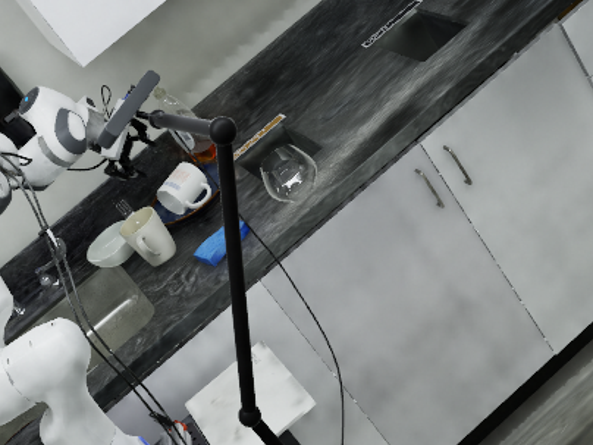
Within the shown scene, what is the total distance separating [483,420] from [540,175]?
66.0 cm

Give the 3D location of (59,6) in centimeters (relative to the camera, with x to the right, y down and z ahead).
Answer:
(-48.8, -44.4, 234.7)

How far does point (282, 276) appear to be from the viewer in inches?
95.55

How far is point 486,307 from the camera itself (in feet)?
8.773

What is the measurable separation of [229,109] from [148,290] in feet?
1.987

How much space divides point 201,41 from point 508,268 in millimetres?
933

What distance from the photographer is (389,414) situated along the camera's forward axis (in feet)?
8.698

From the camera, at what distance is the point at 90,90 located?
277.1 cm

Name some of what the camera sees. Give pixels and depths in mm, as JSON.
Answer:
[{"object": "white mug", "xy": [190, 182], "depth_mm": 2658}, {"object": "clear rounded container", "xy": [286, 165], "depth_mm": 2390}, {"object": "cabinet door", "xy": [529, 163], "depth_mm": 2597}]

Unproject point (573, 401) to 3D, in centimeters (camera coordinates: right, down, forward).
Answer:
(67.7, 43.8, 282.7)

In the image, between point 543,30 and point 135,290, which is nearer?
point 543,30

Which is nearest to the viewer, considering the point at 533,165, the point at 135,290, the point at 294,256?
the point at 294,256

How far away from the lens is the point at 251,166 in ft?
9.183

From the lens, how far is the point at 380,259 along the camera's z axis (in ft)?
8.251

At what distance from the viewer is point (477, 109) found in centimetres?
249.8

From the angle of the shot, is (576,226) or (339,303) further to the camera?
(576,226)

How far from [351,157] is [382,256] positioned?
229mm

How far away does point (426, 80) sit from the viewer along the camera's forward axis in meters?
2.540
